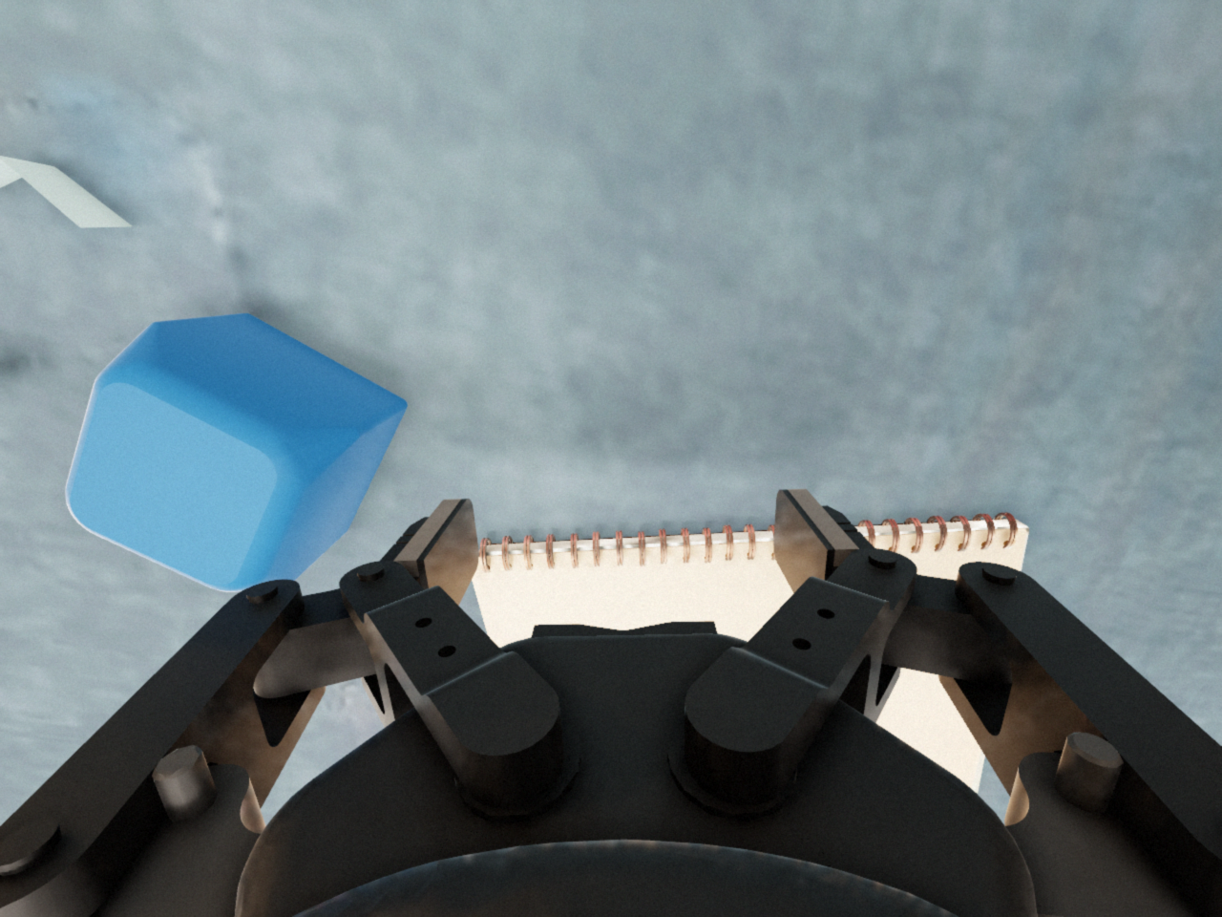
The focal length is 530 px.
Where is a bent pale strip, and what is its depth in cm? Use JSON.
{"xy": [73, 202], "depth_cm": 16.1}
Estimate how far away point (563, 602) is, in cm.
20.7
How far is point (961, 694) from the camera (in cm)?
9.6
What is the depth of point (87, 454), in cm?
13.5
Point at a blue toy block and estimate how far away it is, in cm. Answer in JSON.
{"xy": [205, 453], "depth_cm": 13.5}
